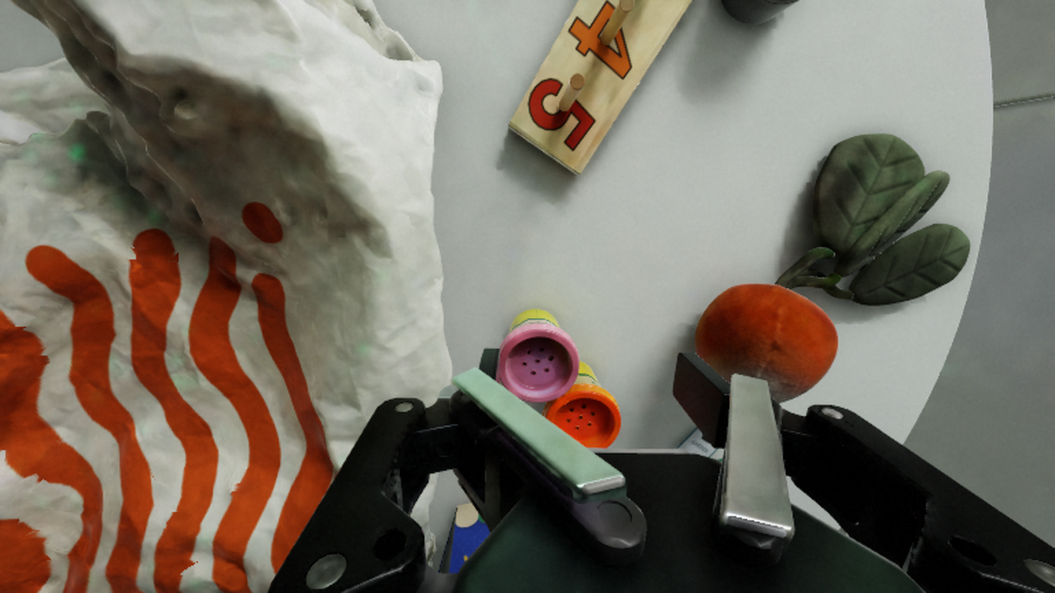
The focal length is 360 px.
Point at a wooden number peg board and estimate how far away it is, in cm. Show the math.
Location: (599, 69)
Edges: (557, 38), (635, 88)
Apparent size = sqrt((635 - 557)^2 + (88 - 38)^2) = 93 px
Physical size: about 5.3 cm
Depth = focal length * physical size / apparent size = 360 * 5.3 / 93 = 20.5 cm
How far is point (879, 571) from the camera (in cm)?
6.4
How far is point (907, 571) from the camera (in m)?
0.07
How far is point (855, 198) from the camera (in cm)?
22.8
